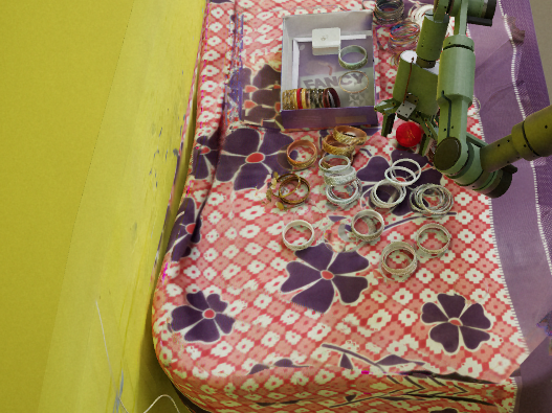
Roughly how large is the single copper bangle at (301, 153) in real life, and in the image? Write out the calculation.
True size ≈ 6.8 cm
Endpoints: (286, 153), (317, 153)
Size in pixels = 317 - 286 = 31 px
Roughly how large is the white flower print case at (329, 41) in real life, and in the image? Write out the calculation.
True size ≈ 6.4 cm
Endpoints: (312, 41), (340, 41)
Size in pixels = 340 - 312 = 28 px
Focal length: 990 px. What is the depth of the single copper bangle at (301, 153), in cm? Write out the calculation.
Distance = focal length · true size / size in pixels = 990 · 6.8 / 31 = 217.2 cm
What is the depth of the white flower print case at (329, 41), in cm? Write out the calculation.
Distance = focal length · true size / size in pixels = 990 · 6.4 / 28 = 226.3 cm
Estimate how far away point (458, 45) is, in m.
1.745
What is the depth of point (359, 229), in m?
1.975
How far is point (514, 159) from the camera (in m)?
1.627
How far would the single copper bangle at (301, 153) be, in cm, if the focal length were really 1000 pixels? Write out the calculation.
Distance = focal length · true size / size in pixels = 1000 · 6.8 / 31 = 219.4 cm
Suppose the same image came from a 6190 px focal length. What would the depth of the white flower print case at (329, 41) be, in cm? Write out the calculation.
Distance = focal length · true size / size in pixels = 6190 · 6.4 / 28 = 1414.9 cm
